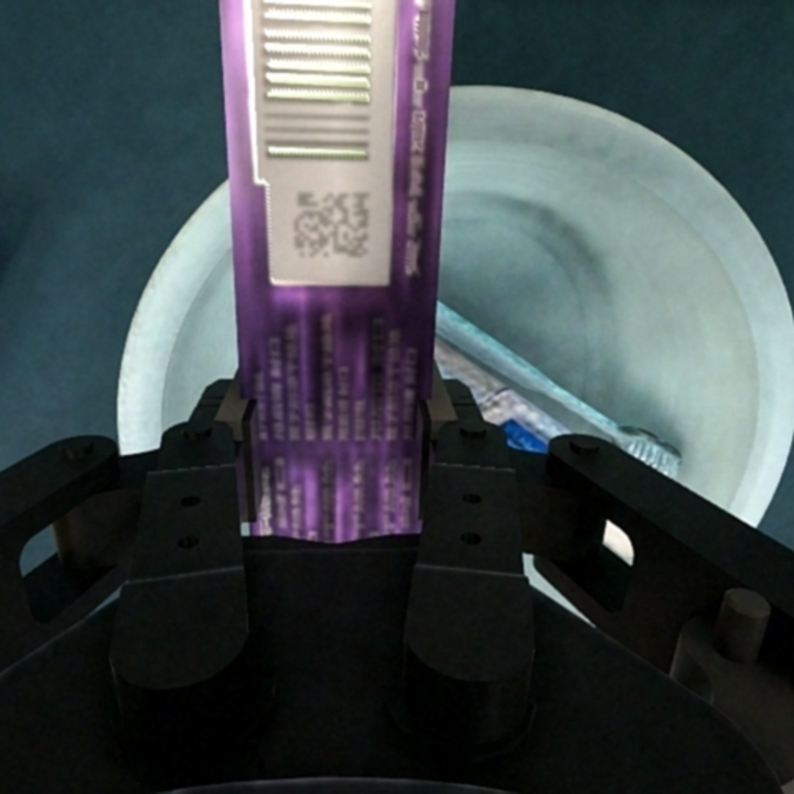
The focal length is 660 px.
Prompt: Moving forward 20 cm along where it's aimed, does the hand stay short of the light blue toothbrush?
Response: No

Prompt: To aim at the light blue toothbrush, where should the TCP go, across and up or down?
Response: Right by 13.6 cm, then down by 7.2 cm

